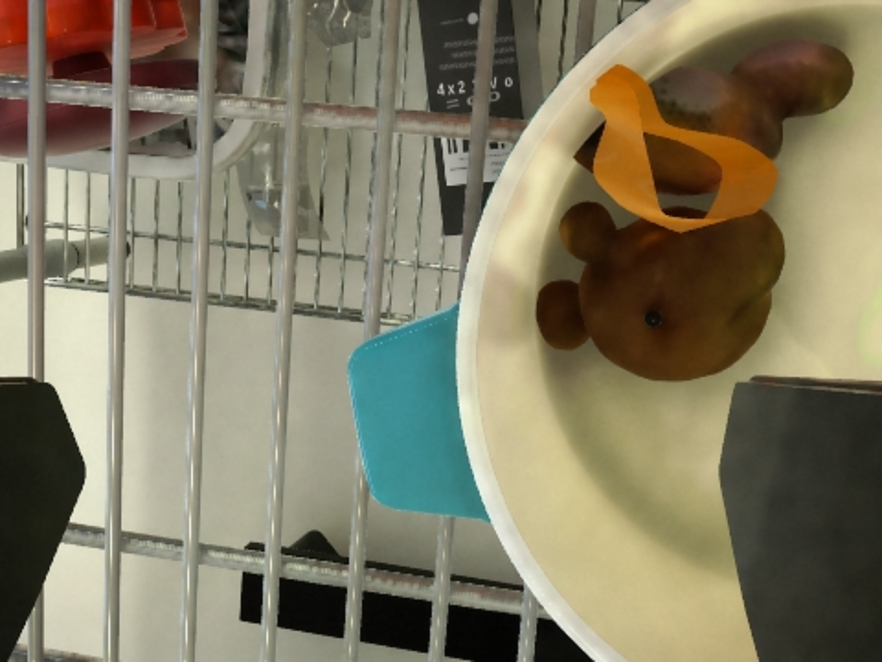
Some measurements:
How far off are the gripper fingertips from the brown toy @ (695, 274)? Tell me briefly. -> Distance from the fingertips to the brown toy @ (695, 274): 10.6 cm.
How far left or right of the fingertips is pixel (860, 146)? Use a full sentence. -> The left/right displacement of pixel (860, 146) relative to the tool tip is 7.7 cm to the right.
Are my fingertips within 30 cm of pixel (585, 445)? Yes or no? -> yes
